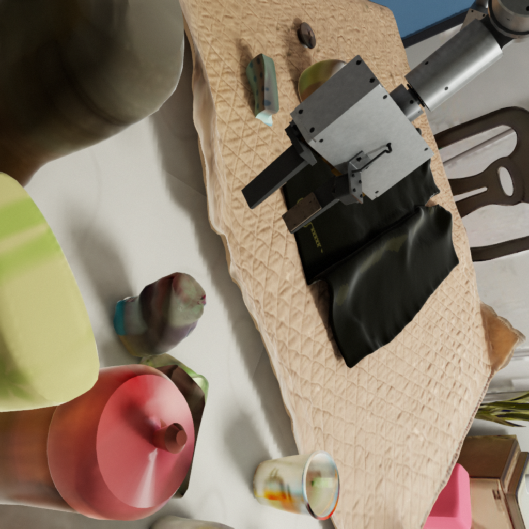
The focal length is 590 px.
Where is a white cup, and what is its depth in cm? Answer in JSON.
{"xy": [319, 493], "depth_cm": 69.9}
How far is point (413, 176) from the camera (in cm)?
126.7
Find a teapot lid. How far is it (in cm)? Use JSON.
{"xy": [304, 39], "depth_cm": 97.9}
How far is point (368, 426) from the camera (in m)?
0.92
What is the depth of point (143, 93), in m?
0.38
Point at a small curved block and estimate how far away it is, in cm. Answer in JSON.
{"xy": [258, 66], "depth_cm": 82.5}
